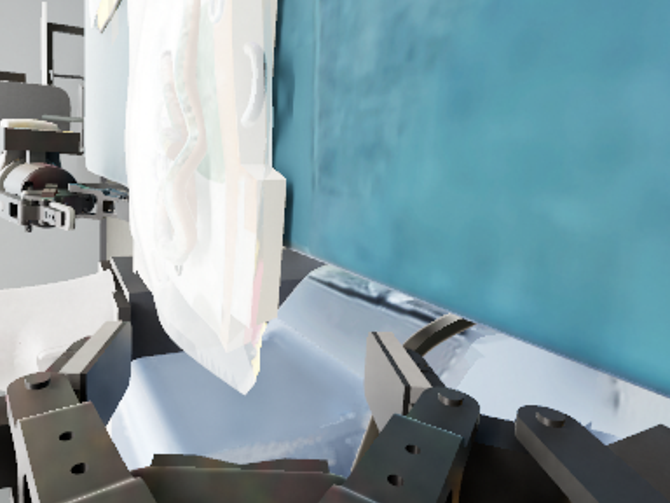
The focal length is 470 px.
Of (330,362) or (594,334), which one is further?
(330,362)

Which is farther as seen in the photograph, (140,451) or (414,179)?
(140,451)

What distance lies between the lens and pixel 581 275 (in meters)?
0.096

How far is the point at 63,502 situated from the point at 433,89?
0.114 m

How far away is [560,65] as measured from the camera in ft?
0.314

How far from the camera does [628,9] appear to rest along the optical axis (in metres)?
0.086

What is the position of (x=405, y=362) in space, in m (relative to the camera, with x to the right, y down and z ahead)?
(0.017, 0.028, 0.130)

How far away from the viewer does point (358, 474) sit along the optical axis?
75mm

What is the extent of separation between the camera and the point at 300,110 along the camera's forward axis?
0.573 ft

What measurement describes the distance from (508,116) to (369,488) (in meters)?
0.079

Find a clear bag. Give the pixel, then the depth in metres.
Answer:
(184, 131), 0.191 metres

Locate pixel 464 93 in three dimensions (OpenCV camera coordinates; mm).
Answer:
(30, -38, 114)

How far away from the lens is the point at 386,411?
0.131 m

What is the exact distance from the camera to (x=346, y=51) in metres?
0.150

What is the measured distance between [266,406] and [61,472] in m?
0.325

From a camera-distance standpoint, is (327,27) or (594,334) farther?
(327,27)

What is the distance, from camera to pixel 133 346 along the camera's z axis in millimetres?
525

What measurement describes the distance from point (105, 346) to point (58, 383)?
0.072 ft
